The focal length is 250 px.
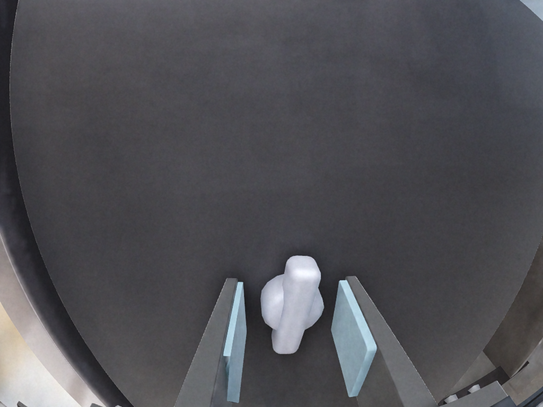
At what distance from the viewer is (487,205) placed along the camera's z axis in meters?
0.104

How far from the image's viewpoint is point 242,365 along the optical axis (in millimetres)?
83

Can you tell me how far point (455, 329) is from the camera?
0.142m

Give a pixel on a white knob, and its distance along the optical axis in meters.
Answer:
[296,291], 0.086 meters

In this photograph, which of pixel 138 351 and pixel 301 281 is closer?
pixel 301 281

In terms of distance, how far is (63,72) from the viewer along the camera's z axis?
0.065 meters

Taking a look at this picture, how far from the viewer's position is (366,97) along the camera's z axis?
0.081 metres

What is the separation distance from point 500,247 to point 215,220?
0.177m

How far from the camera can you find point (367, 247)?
103 millimetres

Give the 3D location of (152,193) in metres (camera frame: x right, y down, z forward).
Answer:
(-0.043, -0.004, 0.086)

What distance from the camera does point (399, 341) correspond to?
0.435 feet

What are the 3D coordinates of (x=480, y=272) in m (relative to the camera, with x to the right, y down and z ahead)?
(0.137, 0.045, 0.122)

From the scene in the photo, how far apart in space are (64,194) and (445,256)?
18.5 cm

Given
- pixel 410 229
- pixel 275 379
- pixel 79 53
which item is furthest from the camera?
pixel 275 379

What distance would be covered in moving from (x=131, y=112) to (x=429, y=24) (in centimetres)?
12.1

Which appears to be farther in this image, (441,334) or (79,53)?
(441,334)

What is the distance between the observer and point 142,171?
82mm
